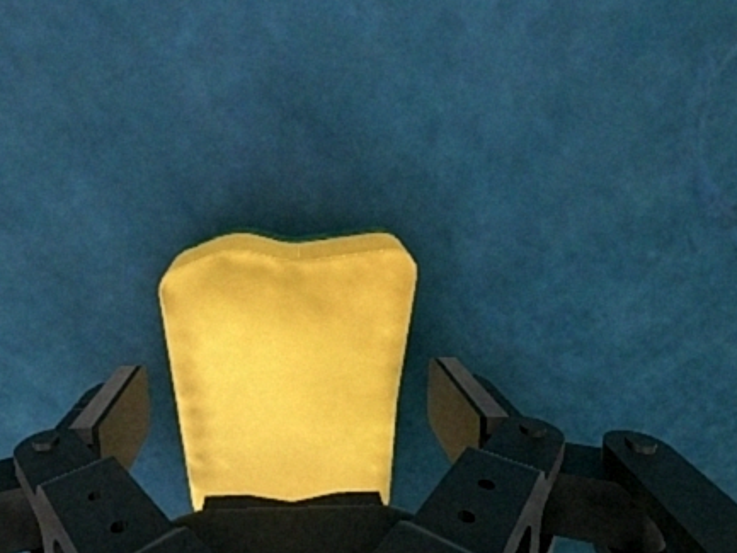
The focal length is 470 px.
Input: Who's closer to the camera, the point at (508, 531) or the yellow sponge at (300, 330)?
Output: the point at (508, 531)
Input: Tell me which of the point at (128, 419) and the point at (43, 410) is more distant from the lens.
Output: the point at (43, 410)
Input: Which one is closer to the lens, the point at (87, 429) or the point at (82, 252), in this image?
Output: the point at (87, 429)
